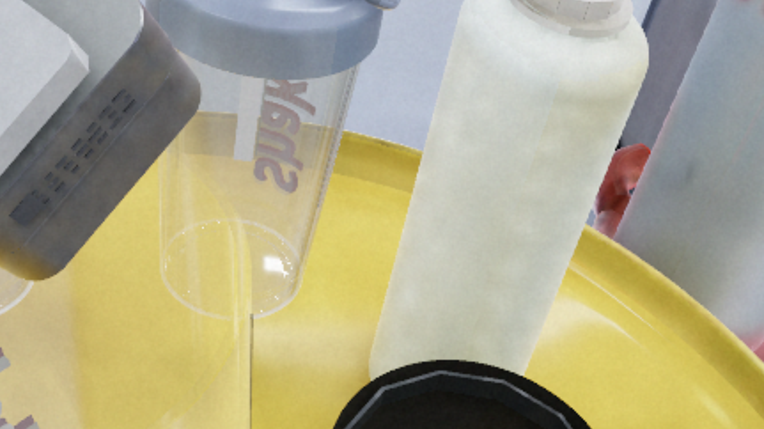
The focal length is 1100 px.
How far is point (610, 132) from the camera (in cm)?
38.5
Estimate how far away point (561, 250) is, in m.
0.42
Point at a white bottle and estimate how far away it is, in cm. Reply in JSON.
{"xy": [569, 31], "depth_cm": 36.1}
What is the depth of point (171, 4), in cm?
40.3
